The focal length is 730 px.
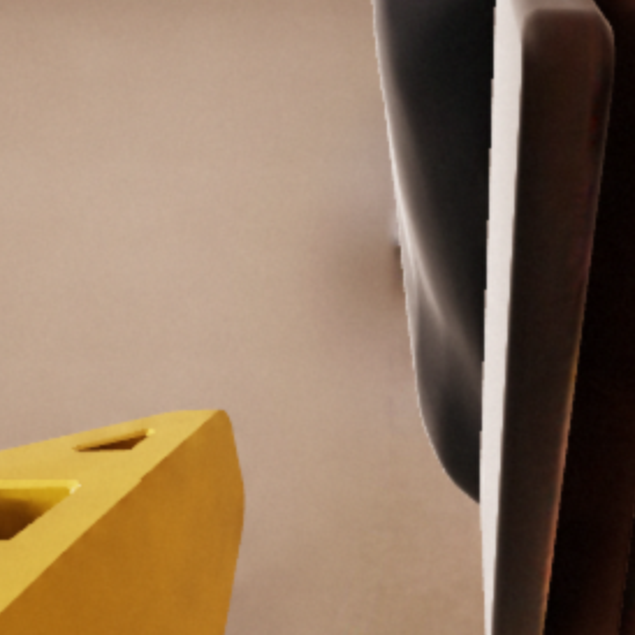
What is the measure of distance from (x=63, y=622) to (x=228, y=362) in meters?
0.476

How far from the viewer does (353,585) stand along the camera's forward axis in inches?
22.18

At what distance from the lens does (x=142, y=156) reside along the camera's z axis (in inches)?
18.99

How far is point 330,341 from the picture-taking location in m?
0.501

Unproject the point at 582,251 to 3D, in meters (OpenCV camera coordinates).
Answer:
(0.042, -0.010, 0.108)

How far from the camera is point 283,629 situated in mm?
588

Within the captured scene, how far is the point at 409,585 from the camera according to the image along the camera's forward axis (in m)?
0.555

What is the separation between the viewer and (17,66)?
1.569ft

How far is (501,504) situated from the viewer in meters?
0.144

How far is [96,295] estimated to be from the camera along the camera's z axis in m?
0.520

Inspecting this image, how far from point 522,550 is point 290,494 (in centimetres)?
40.8

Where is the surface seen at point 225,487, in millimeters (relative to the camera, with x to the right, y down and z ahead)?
(-8, 17, 77)

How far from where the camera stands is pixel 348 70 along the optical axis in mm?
440

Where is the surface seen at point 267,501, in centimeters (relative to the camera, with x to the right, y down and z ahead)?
(-3.1, 13.5, 55.1)
